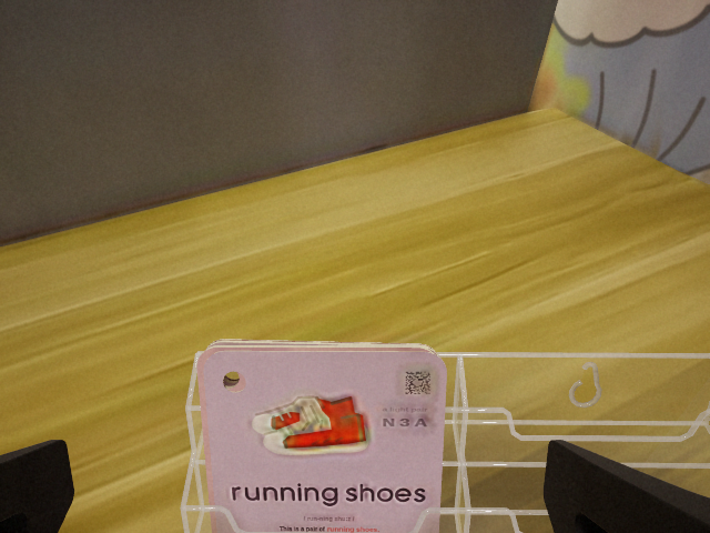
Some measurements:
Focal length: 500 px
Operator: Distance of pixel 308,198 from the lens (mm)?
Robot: 431 mm.
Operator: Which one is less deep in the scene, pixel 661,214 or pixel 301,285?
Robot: Pixel 301,285.
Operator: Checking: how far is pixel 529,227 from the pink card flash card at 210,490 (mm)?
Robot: 311 mm.
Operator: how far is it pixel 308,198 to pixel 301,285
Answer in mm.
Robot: 108 mm.
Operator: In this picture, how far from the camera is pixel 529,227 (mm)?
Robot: 398 mm.
